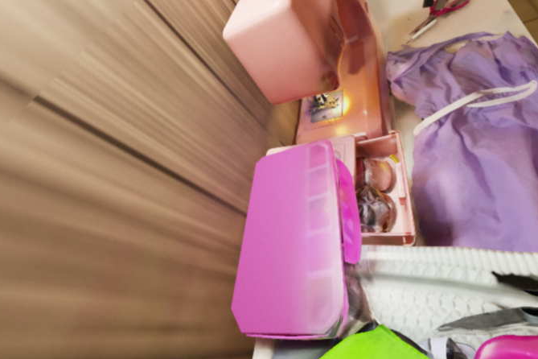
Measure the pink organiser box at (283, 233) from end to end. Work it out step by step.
Real size ≈ 19.5 cm
Opposite edges: (277, 153), (292, 339)
Size in the image = √((292 - 277)² + (339 - 153)²) = 187 px
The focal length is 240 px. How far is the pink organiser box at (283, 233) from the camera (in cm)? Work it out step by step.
Depth = focal length × real size / size in the image = 240 × 19.5 / 187 = 25.0 cm
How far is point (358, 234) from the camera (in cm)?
22.2
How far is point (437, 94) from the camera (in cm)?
43.6
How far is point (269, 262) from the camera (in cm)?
23.7
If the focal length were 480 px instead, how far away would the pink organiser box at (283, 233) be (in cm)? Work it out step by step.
Depth = focal length × real size / size in the image = 480 × 19.5 / 187 = 50.1 cm
